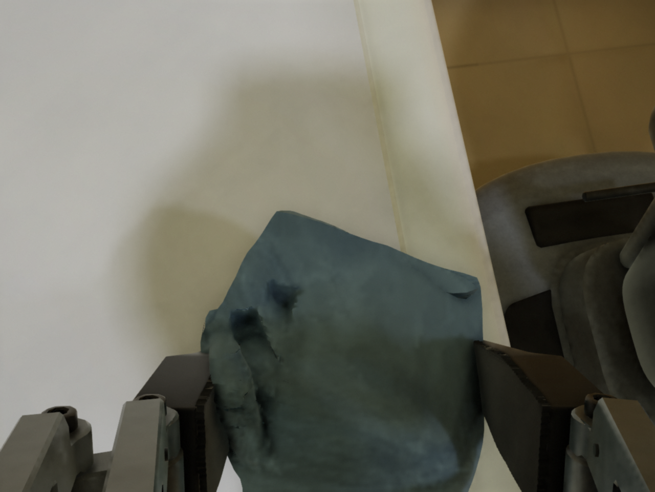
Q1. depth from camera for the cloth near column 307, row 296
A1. ~150 millimeters.

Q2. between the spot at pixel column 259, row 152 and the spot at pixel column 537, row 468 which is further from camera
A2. The spot at pixel column 259, row 152.

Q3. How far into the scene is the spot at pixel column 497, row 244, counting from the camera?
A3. ~801 millimeters.

